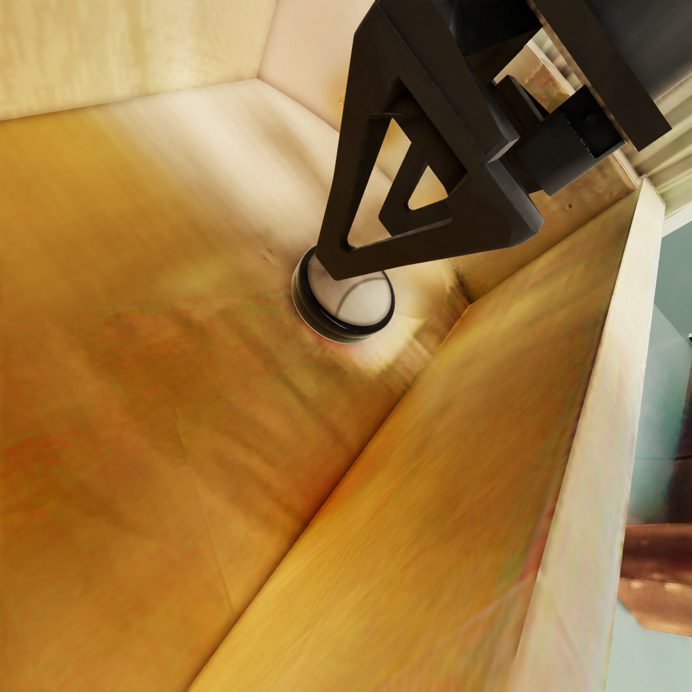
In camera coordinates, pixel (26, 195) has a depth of 14.3 centimeters.
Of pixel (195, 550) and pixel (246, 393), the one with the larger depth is pixel (246, 393).
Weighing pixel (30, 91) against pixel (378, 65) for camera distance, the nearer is pixel (378, 65).
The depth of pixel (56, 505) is 11.0 centimeters.
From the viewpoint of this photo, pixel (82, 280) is 13.9 centimeters away.
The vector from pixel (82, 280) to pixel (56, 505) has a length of 7.8 centimeters.
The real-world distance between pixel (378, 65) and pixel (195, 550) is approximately 14.9 centimeters.
